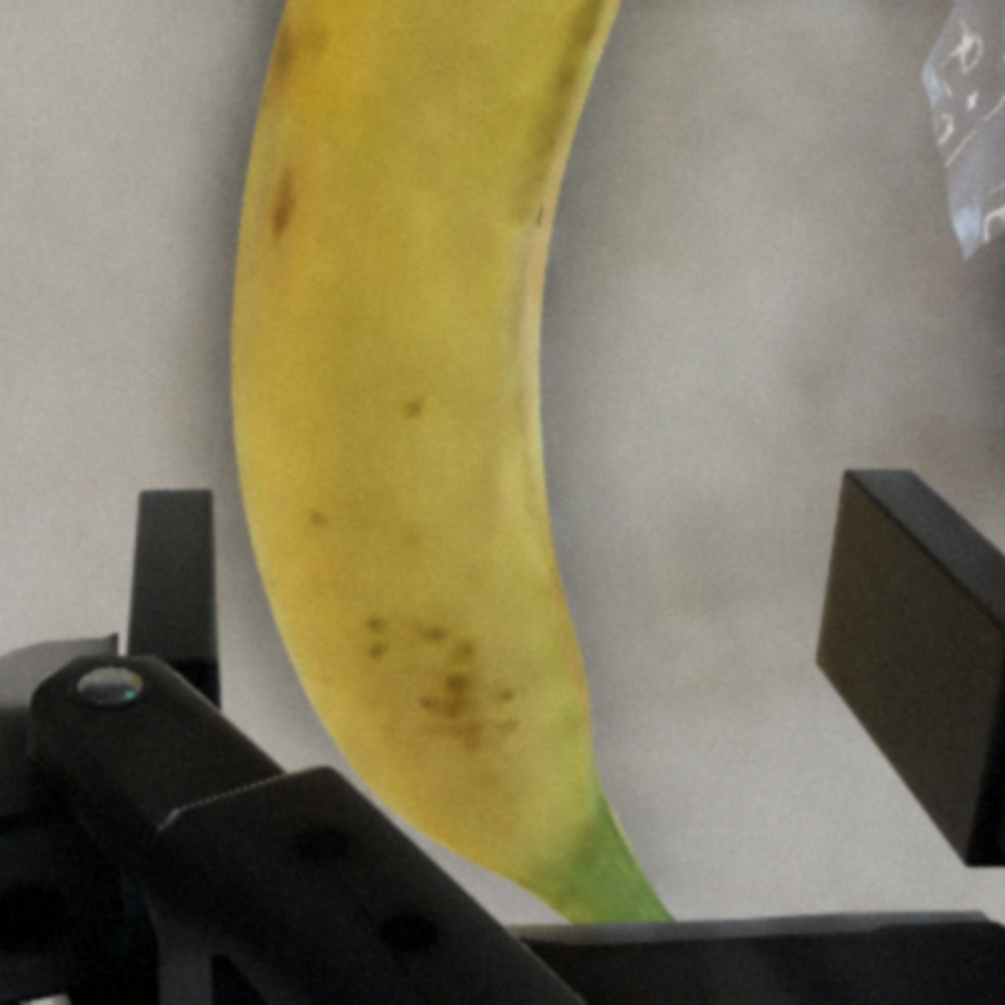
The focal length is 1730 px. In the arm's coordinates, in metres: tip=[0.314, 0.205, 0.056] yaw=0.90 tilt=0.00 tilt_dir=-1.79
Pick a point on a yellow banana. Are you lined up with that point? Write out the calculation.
Yellow banana: at (383, 395)
Where the gripper would land: (459, 415)
Offset right in the picture ≈ -0.009 m
Offset up in the picture ≈ 0.003 m
Picture right, in the arm's axes = (cos(yaw), sin(yaw)) = (cos(0.90), sin(0.90)) = (0.622, 0.783)
Picture up, in the arm's axes = (-sin(yaw), cos(yaw)) = (-0.783, 0.622)
Move = offset right * picture right + offset up * picture up = -0.009 * (0.622, 0.783) + 0.003 * (-0.783, 0.622) = (-0.008, -0.005) m
Target = tip + move = (0.314, 0.205) + (-0.008, -0.005) = (0.306, 0.200) m
Distance to move = sqrt((-0.008)^2 + (-0.005)^2) = 0.009 m
Lined up (within 0.02 m)? 0.009 < 0.02, so yes
